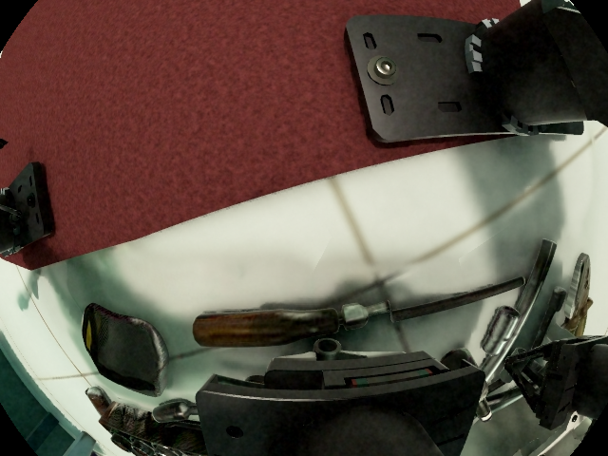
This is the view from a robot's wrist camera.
Query: Tell me the distance from the camera to the socket at pixel <493, 339>. In cm, please. Answer in a sentence.
Result: In this image, the depth of the socket at pixel <493, 339> is roughly 14.0 centimeters.
Query: From the viewpoint of this shot, is the screwdriver at pixel <299, 325> under 20 centimeters away? Return a boolean.
Result: True
Query: Need depth of the surface at <458, 61> from the camera. In cm, please. Answer in a sentence.
Result: The z-distance from the camera to the surface at <458, 61> is 8.8 centimeters.
Query: Compare the depth of the surface at <419, 48> and the surface at <221, 85>; which is closer to the camera? Answer in a sentence.
Result: From the camera's viewpoint, the closer of the surface at <419, 48> and the surface at <221, 85> is the surface at <419, 48>.
